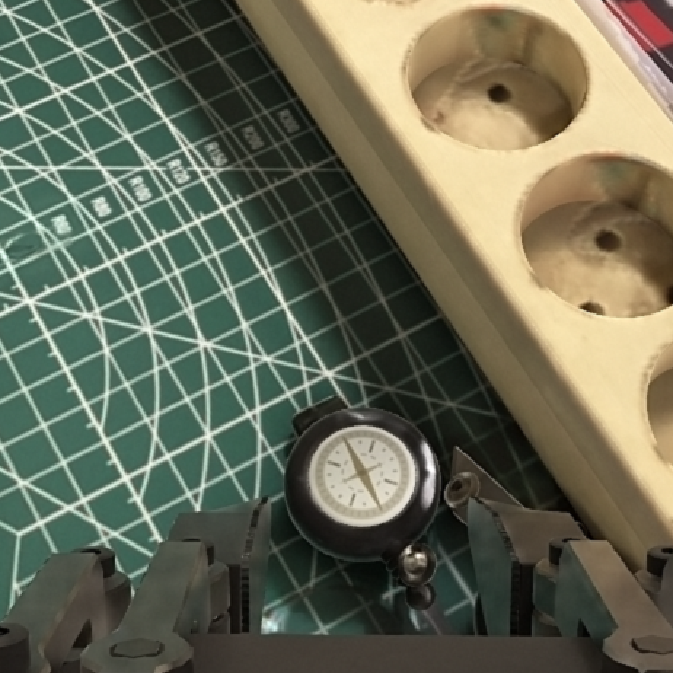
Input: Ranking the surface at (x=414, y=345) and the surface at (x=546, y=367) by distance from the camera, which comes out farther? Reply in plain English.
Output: Looks like the surface at (x=414, y=345).
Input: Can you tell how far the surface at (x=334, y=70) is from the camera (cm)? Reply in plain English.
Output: Looks like 28.1 cm.
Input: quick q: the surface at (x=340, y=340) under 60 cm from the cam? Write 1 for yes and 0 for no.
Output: 1
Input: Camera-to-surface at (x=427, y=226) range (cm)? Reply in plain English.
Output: 27.0 cm.
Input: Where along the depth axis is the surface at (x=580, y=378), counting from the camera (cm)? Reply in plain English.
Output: 23.5 cm or so.
